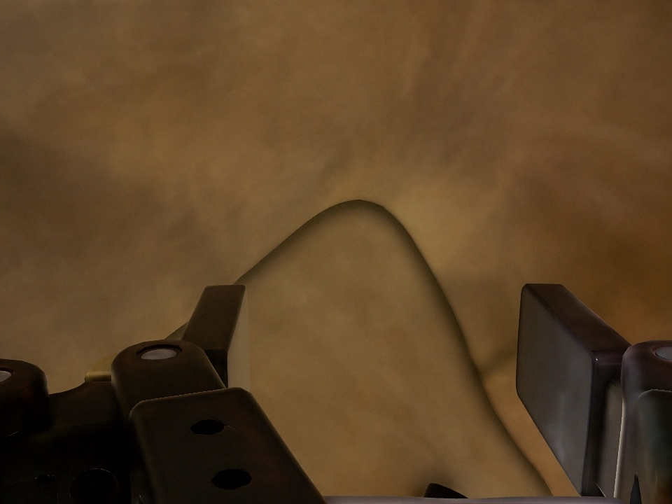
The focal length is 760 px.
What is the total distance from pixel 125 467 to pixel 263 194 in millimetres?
128

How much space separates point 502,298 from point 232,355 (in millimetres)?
131

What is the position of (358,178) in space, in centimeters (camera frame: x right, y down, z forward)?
(0.7, -2.4, 24.2)

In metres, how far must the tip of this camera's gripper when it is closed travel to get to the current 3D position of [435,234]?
0.111

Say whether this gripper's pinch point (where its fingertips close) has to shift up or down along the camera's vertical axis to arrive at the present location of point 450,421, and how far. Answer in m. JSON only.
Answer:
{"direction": "down", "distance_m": 0.041}

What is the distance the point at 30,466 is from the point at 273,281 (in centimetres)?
17.6

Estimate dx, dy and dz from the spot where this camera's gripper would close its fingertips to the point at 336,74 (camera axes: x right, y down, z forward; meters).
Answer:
(-0.008, -0.056, 0.030)

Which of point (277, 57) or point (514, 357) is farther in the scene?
point (514, 357)

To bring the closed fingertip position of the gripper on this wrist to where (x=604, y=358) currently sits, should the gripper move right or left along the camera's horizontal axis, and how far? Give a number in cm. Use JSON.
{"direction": "right", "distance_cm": 2.7}

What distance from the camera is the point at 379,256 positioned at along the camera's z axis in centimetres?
26.7

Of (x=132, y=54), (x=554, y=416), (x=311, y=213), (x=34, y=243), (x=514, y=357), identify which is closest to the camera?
(x=554, y=416)

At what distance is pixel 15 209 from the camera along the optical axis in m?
0.149

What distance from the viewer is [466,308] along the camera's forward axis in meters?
0.249

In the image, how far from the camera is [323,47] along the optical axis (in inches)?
6.37

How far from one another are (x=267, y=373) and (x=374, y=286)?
0.048 m

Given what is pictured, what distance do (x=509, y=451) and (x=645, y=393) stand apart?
0.623 ft

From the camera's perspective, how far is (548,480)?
0.246 meters

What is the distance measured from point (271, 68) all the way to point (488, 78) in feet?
0.160

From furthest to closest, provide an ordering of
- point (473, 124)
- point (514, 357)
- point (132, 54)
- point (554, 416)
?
point (514, 357)
point (473, 124)
point (132, 54)
point (554, 416)

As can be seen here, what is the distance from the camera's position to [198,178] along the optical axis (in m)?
0.180

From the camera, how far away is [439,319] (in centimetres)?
26.4

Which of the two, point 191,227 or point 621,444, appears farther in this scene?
point 191,227

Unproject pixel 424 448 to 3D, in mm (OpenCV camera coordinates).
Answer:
(29, 64, 249)

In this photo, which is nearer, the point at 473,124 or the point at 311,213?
the point at 473,124

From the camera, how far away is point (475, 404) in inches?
10.08

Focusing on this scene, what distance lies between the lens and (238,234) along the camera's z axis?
0.720 ft

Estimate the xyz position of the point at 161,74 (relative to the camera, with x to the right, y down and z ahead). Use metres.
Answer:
(-0.034, -0.035, 0.147)
